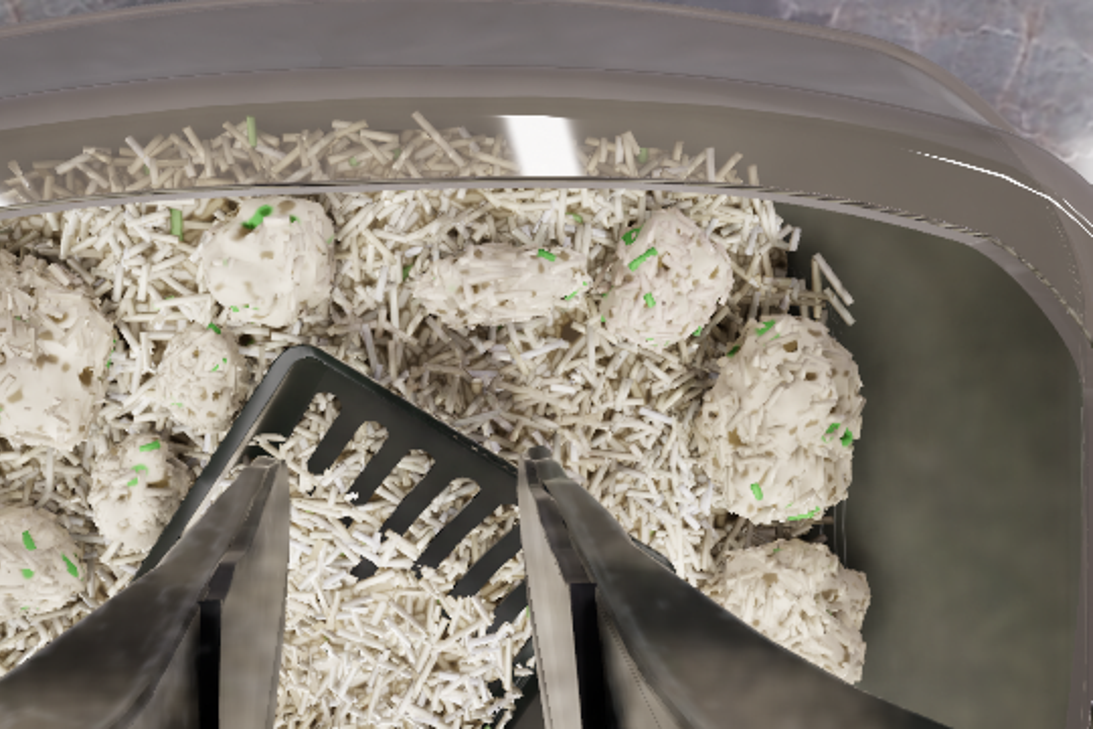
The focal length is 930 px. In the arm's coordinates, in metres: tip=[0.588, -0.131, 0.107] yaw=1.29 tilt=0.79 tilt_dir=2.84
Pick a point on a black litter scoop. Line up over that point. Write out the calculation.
Black litter scoop: at (284, 375)
Where the gripper would land: (406, 373)
Offset right in the picture ~ -0.024 m
Offset up in the picture ~ 0.004 m
Picture right, in the arm's axes = (cos(yaw), sin(yaw)) = (cos(1.29), sin(1.29)) = (0.277, 0.961)
Picture up, in the arm's axes = (-sin(yaw), cos(yaw)) = (-0.961, 0.277)
Move = offset right * picture right + offset up * picture up = -0.024 * (0.277, 0.961) + 0.004 * (-0.961, 0.277) = (-0.010, -0.022) m
Target = tip + move = (0.588, -0.131) + (-0.010, -0.022) = (0.578, -0.153) m
Length of the move = sqrt((-0.010)**2 + (-0.022)**2) = 0.024 m
Lined up to begin with (within 0.02 m)? 0.024 >= 0.02, so no
